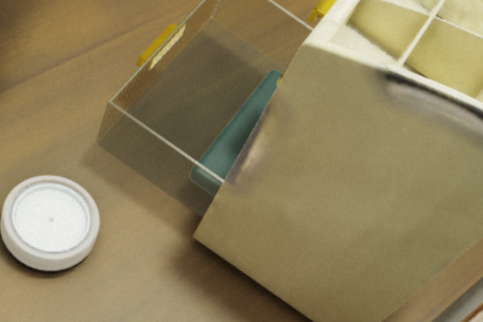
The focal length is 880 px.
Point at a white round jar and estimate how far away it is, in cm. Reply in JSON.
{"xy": [64, 228], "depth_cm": 65.3}
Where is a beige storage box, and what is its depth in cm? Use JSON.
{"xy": [435, 146], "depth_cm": 49.5}
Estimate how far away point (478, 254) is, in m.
0.785
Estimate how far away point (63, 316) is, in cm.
64.5
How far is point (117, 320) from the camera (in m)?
0.656
